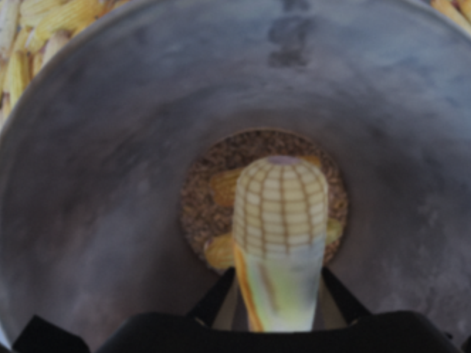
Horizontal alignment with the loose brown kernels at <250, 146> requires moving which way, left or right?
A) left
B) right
A) left
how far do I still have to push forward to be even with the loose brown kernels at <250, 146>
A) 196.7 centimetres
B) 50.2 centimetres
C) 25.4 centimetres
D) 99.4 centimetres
C) 25.4 centimetres
